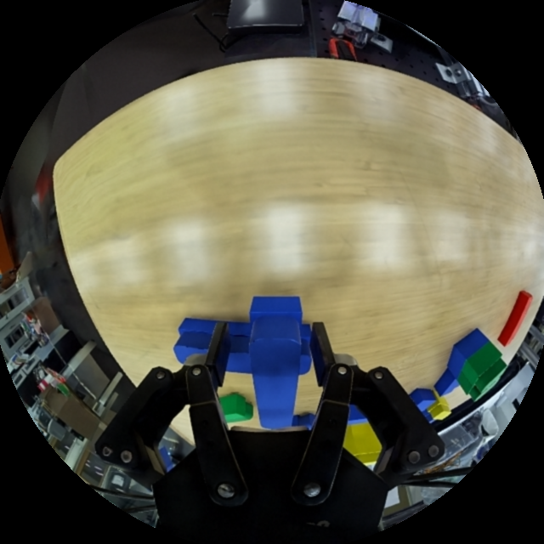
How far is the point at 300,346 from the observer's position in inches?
3.68

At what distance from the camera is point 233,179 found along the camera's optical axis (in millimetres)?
133

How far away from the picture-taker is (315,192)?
13.4 cm

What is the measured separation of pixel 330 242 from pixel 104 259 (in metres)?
0.236

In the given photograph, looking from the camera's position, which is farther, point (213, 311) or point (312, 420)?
point (312, 420)

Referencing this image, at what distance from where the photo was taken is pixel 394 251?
0.149 m

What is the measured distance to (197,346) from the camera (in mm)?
149

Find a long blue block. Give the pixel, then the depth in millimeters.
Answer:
[273,406], 120 millimeters

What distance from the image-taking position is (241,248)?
0.154 m

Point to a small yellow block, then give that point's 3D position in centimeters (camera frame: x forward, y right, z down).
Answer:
(440, 404), at (21.6, 33.7, 26.4)

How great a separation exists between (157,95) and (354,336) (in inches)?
12.07

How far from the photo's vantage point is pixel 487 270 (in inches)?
5.83

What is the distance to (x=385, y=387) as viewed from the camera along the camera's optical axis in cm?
6.7

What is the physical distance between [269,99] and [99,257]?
0.236m

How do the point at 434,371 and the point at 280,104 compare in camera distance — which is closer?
the point at 280,104

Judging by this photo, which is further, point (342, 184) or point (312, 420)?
point (312, 420)

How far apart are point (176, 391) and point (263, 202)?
0.438 ft

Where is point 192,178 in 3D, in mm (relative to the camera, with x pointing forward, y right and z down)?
(132, -63, -73)

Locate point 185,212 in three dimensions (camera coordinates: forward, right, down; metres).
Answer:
(0.143, -0.071, -0.049)
